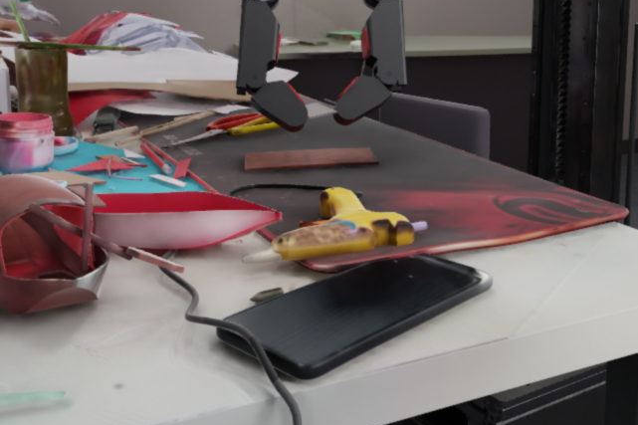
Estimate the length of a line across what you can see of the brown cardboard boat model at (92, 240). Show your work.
Real size ≈ 7.2 cm
Edge pixels: (92, 182), (92, 300)
Apparent size = 300 - 182 = 118 px
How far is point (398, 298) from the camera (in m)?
0.49
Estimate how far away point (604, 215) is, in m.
0.67
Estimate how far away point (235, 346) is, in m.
0.44
